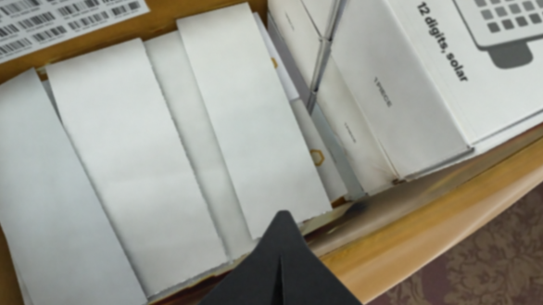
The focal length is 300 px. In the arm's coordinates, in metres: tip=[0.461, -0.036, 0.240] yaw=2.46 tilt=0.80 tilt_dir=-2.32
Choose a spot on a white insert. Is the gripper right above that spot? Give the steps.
White insert: at (101, 291)
Spot straight below the gripper: (275, 234)
Gap right in the image ≈ -0.150 m
Gap up in the image ≈ -0.047 m
Image right, in the arm's axes = (cos(yaw), sin(yaw)) = (cos(2.46), sin(2.46)) = (-0.777, 0.630)
Image up, in the arm's axes = (-sin(yaw), cos(yaw)) = (-0.630, -0.777)
Move = gap right × image right + gap up × image up = -0.150 × (-0.777, 0.630) + (-0.047) × (-0.630, -0.777) = (0.146, -0.058) m
Goal = tip + move = (0.461, -0.036) + (0.146, -0.058) = (0.607, -0.094) m
Length of the move = √(0.146² + (-0.058)²) = 0.157 m
Lined up (within 0.02 m)? 0.157 ≥ 0.02, so no
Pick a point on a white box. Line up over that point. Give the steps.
White box: at (302, 47)
Spot straight below the gripper: (275, 234)
Gap right in the image ≈ 0.028 m
Gap up in the image ≈ 0.186 m
Image right, in the arm's axes = (cos(yaw), sin(yaw)) = (cos(2.46), sin(2.46)) = (-0.777, 0.630)
Image up, in the arm's axes = (-sin(yaw), cos(yaw)) = (-0.630, -0.777)
Move = gap right × image right + gap up × image up = 0.028 × (-0.777, 0.630) + 0.186 × (-0.630, -0.777) = (-0.139, -0.127) m
Goal = tip + move = (0.461, -0.036) + (-0.139, -0.127) = (0.322, -0.163) m
Length of the move = √((-0.139)² + (-0.127)²) = 0.188 m
Lined up already (within 0.02 m)? 0.188 ≥ 0.02, so no
